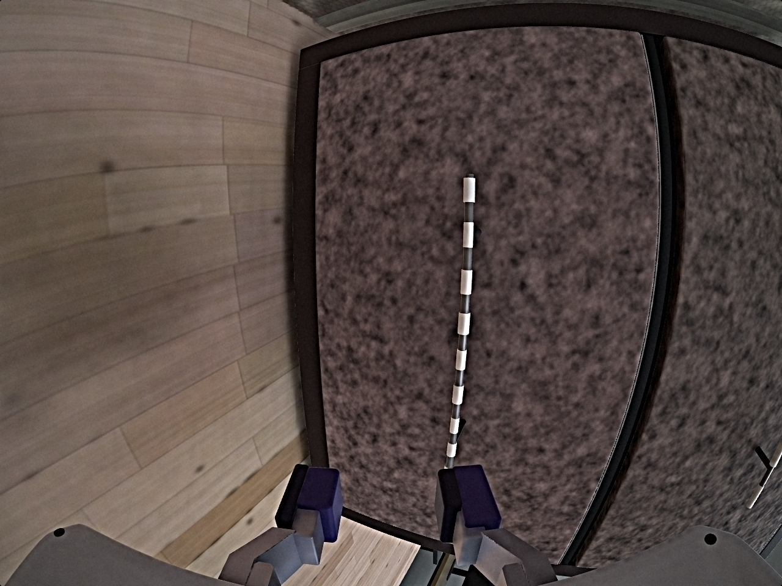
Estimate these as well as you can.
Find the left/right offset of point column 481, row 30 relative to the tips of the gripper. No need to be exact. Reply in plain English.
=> The sideways correction needed to align the end effector with point column 481, row 30 is 5 cm to the right.
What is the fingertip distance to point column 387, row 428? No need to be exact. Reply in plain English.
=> Distance from the claw tips to point column 387, row 428 is estimated at 11 cm.
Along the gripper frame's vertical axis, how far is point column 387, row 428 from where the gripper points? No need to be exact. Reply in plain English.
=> For the arm to point straight at point column 387, row 428, its up/down shift in gripper coordinates is 4 cm down.
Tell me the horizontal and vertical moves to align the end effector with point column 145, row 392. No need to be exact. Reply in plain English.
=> Aiming the tool tip at point column 145, row 392 without moving forward requires 14 cm to the left and 1 cm up.
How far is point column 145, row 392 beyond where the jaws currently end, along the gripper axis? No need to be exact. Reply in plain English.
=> The approach depth from the fingertips to point column 145, row 392 is about 4 cm.
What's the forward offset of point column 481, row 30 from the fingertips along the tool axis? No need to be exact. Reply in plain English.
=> Projected onto the approach axis, the distance from the fingertips to point column 481, row 30 comes to 7 cm.
